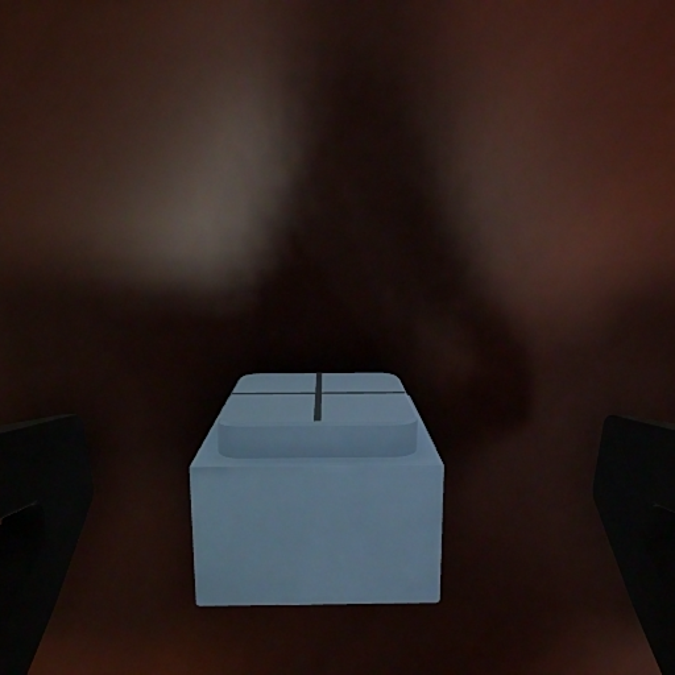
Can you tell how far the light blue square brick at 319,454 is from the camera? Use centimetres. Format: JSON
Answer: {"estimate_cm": 7.7}
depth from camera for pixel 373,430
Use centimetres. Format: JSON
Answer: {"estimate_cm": 7.7}
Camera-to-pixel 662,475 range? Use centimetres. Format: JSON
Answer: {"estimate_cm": 7.3}
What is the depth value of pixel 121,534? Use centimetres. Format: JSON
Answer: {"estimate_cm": 11.0}
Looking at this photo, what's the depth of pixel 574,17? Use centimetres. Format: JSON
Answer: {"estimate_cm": 9.6}
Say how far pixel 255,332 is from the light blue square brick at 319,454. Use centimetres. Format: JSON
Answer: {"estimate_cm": 3.3}
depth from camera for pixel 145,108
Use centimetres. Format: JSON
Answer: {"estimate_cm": 9.7}
